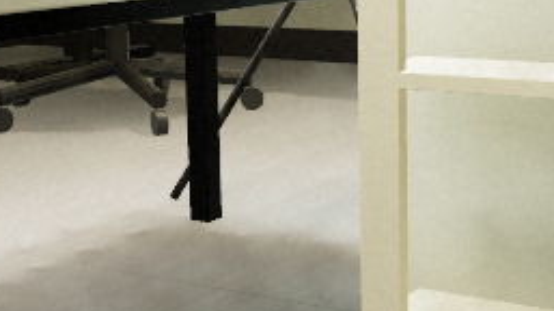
Report the depth value at point (496, 299). Use cm.
Answer:
85.5 centimetres
Which is more close to camera, point (414, 145) or point (255, 273)?
Answer:
point (414, 145)
Which has the larger distance to the camera, point (436, 212) or point (115, 245)?
Answer:
point (115, 245)
How far away does point (490, 145) sit from the point where this was shot in cm?
Answer:
83.6 centimetres
Quick one: depth of point (520, 65) in cm?
Answer:
79.0 centimetres
